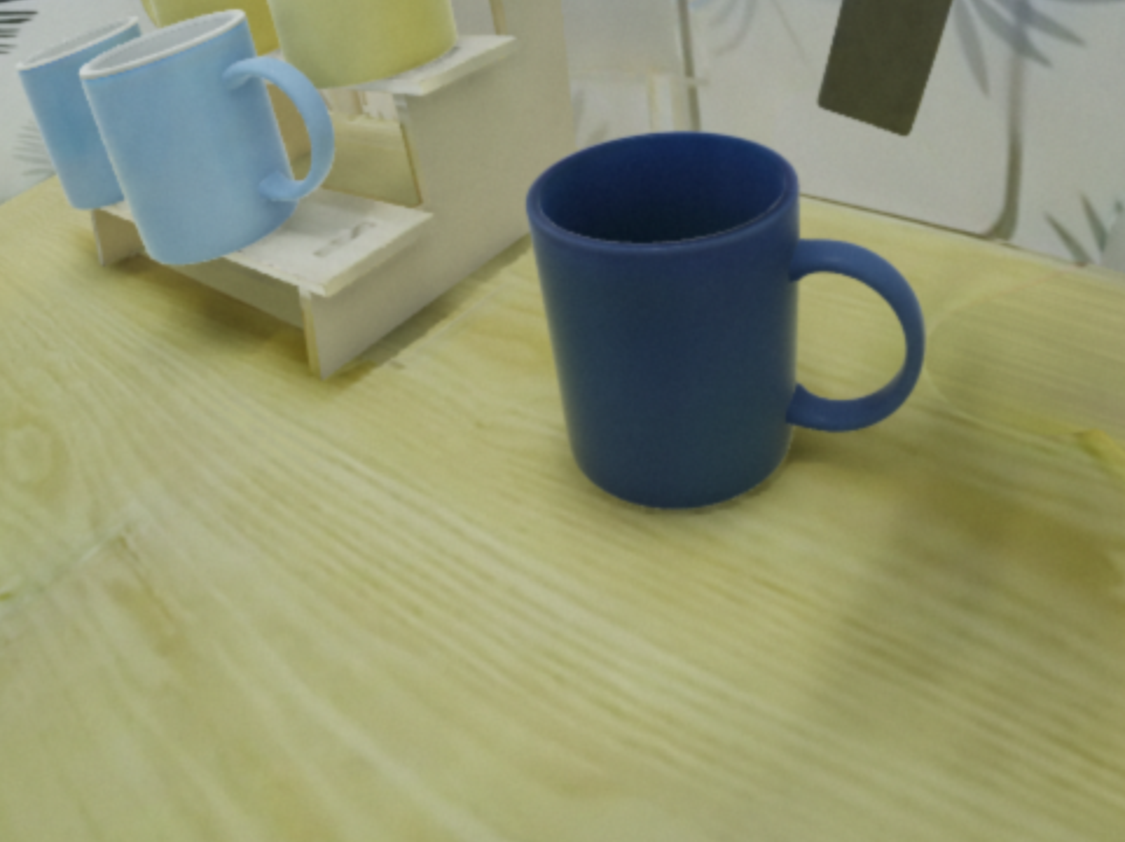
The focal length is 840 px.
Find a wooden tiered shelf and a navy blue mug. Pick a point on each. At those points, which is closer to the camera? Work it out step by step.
Wooden tiered shelf: at (494, 97), depth ≈ 38.9 cm
Navy blue mug: at (618, 230), depth ≈ 28.3 cm
Comparison: 28.3 < 38.9
Closer to the camera: navy blue mug
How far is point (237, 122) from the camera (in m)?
0.336
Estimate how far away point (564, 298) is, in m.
0.231
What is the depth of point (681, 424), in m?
0.235
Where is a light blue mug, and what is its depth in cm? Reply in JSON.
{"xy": [209, 115], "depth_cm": 32.6}
